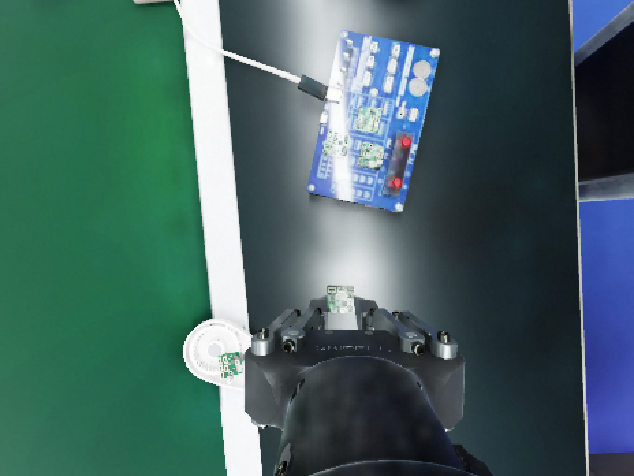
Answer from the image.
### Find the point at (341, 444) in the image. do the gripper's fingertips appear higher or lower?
higher

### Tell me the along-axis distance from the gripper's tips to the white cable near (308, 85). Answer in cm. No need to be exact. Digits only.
4

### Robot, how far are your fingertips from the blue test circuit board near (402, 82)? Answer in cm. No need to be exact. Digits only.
22

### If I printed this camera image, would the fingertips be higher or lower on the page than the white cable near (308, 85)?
lower

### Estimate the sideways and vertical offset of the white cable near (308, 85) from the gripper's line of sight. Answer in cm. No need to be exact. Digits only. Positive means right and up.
[-3, 20]

